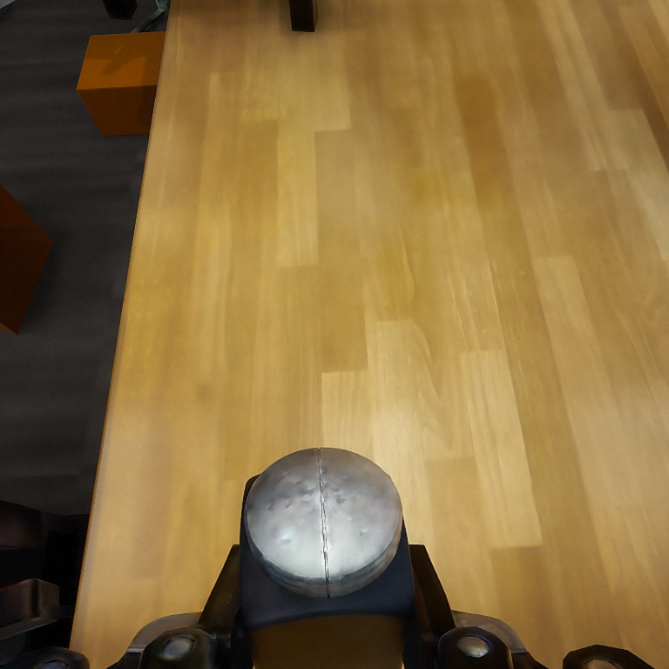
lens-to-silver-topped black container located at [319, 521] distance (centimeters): 9.8
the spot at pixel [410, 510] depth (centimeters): 26.8
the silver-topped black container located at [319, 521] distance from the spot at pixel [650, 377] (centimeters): 26.6
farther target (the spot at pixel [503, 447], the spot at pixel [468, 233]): spot at pixel [468, 233]
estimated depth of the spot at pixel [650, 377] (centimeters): 29.3
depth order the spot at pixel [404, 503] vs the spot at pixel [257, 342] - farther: spot at pixel [257, 342]
